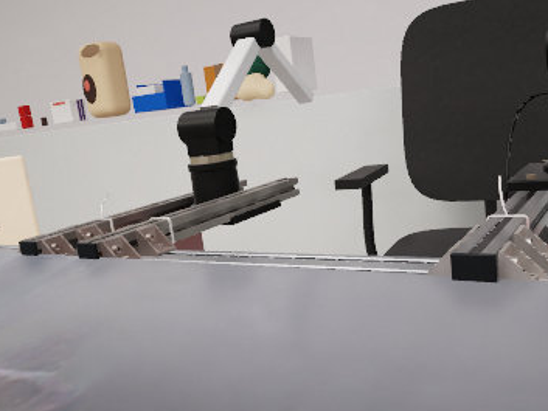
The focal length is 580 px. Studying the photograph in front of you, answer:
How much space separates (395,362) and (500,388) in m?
0.054

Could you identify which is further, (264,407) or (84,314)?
(84,314)

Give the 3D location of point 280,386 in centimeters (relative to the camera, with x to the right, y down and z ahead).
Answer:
(0.3, 8.8, 27.7)

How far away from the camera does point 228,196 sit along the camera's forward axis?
32.38 inches

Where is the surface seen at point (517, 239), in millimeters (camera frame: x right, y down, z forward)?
(181, 26, 423)

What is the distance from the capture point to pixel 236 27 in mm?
954

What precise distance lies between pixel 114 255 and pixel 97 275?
6.4 centimetres

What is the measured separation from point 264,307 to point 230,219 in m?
0.407

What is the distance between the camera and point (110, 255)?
0.604 m

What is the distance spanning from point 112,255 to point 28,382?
0.939 feet

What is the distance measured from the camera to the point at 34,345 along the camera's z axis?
379 millimetres

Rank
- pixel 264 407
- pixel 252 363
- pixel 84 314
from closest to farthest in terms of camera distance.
1. pixel 264 407
2. pixel 252 363
3. pixel 84 314

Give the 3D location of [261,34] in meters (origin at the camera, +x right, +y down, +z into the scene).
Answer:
(-0.019, -0.271, 0.928)

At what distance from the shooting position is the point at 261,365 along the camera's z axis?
0.304m

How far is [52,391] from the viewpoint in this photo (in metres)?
0.306

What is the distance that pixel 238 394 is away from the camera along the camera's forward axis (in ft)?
0.902

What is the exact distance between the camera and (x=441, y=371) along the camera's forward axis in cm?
27.1

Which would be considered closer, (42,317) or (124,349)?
(124,349)

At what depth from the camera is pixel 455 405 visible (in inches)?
9.44

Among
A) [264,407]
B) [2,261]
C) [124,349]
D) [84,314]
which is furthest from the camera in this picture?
[2,261]

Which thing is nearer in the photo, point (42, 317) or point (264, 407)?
point (264, 407)

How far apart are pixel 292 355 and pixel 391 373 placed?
5.8 cm

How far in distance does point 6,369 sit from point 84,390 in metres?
0.072
